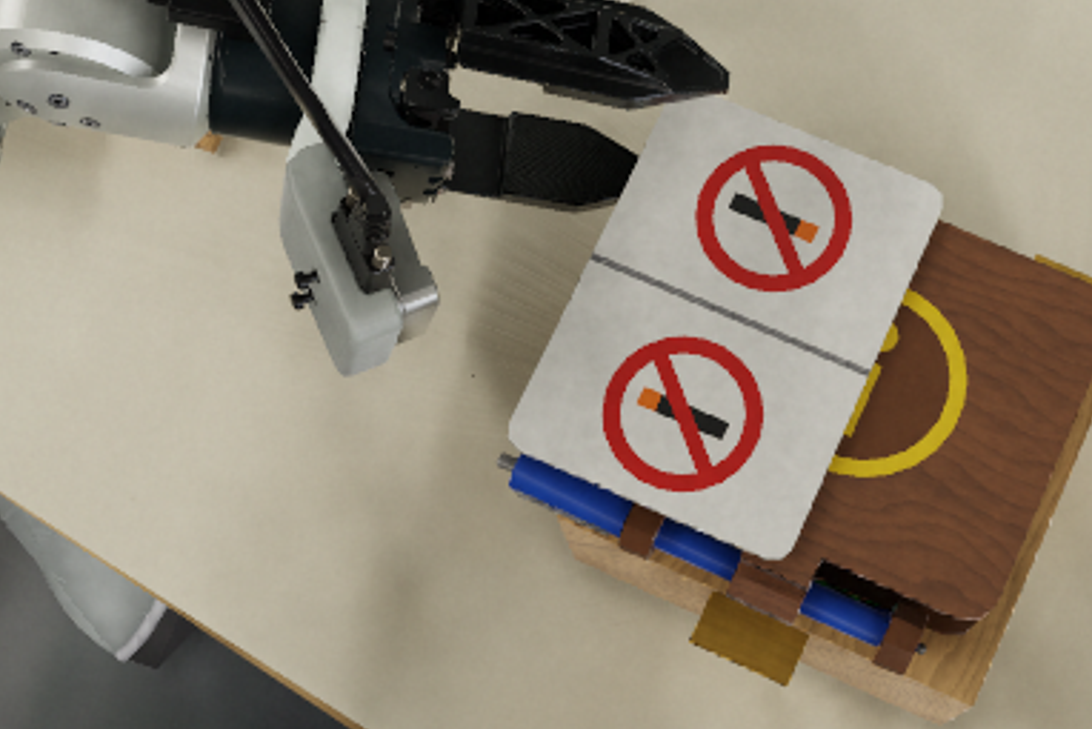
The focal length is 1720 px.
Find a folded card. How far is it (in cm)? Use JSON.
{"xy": [718, 235], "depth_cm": 52.6}
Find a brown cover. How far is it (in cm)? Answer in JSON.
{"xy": [973, 347], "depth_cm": 52.0}
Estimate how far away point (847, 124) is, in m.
0.666
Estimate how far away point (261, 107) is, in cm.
48.3
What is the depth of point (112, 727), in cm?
138.5
